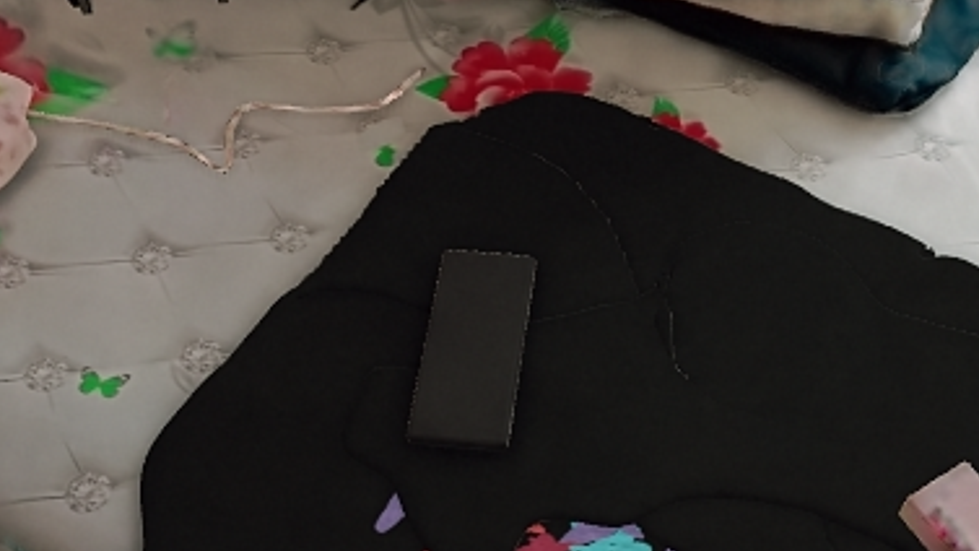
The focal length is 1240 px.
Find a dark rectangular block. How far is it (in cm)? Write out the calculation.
Location: (494, 300)
Endpoints: (425, 342), (521, 357)
Size in the image = sqrt((521 - 425)**2 + (357 - 342)**2) = 97 px
Real size ~ 7.1 cm
Distance from the camera = focal length * real size / size in the image = 1240 * 7.1 / 97 = 90.8 cm
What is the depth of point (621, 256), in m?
0.962
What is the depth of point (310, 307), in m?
0.933
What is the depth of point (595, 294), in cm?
94.1
